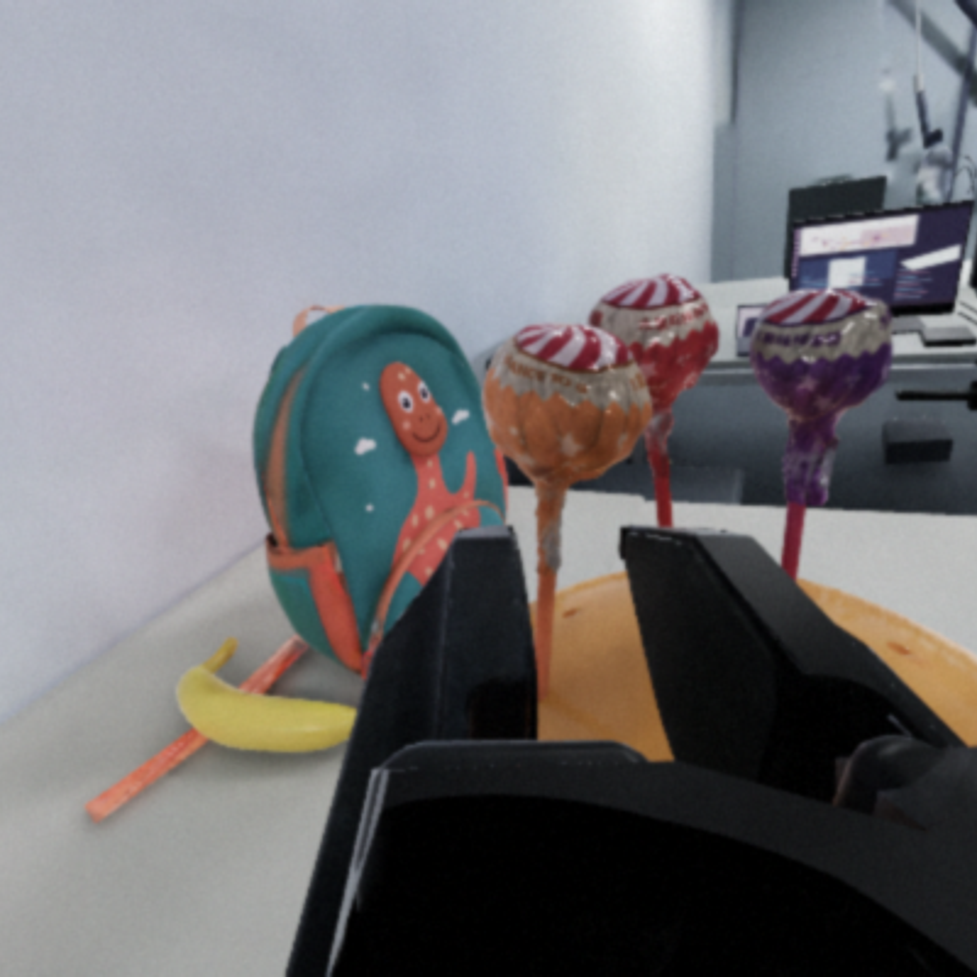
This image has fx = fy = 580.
How far ahead along the tool axis is the yellow banana at x=211, y=704 from the TCP? Answer in a sentence.

The yellow banana at x=211, y=704 is 235 millimeters ahead.

In 3D, how far are the fingertips from the purple lollipop at x=814, y=360? Tell me briefly.

Roughly 61 millimeters.

Quick one: gripper-relative move to point x=672, y=311, all three components? Tell me briefly.

Looks like 24 millimeters right, 35 millimeters up and 35 millimeters forward.

